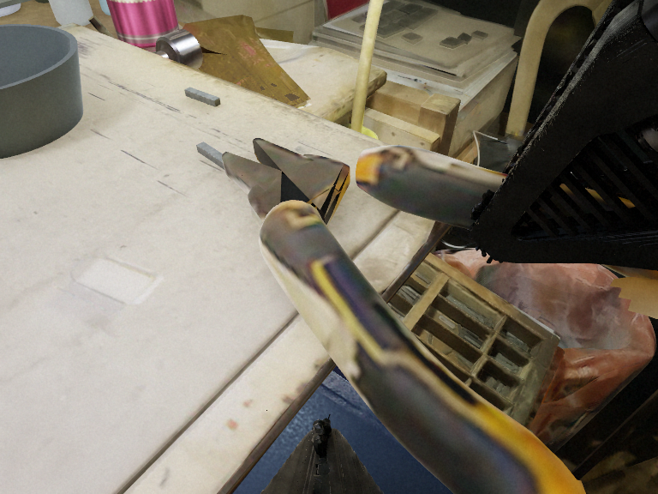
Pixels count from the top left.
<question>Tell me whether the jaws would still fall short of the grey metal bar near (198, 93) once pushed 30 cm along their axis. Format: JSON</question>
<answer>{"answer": false}</answer>
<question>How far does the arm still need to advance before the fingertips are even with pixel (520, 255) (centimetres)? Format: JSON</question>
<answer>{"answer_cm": 5.5}</answer>
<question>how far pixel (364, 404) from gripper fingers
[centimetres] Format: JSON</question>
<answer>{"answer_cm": 38.3}</answer>
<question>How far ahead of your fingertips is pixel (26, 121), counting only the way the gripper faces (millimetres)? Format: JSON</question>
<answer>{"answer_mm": 121}</answer>
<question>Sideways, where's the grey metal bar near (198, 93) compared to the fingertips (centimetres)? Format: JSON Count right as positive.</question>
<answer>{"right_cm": -7.1}</answer>
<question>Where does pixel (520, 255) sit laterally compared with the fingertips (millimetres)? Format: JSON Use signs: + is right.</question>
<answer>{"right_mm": 63}</answer>
